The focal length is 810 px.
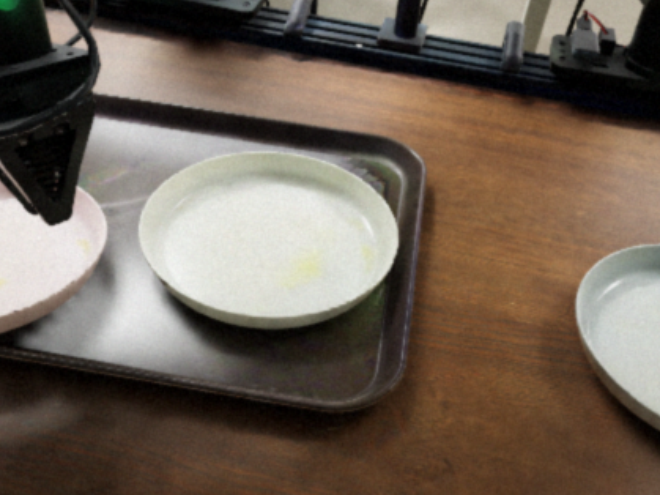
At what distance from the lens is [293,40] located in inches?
32.44

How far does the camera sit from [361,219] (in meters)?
0.624

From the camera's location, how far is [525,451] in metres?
0.481

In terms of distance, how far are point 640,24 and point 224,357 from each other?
0.511 m

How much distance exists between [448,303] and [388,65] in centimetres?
33.4

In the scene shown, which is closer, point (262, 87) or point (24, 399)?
point (24, 399)

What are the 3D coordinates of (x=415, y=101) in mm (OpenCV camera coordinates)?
(81, -139, 778)

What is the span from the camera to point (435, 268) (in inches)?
23.56

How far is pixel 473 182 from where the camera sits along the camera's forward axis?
0.686 meters

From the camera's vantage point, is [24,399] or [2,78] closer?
[2,78]

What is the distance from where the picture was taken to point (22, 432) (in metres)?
0.462

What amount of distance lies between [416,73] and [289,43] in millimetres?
134

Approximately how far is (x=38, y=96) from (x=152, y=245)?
6.67 inches

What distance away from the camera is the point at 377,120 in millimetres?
747

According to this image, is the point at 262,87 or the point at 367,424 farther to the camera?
the point at 262,87

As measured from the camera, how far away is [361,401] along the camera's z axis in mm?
476

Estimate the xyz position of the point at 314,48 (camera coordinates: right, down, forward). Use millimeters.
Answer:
(-16, -203, 831)
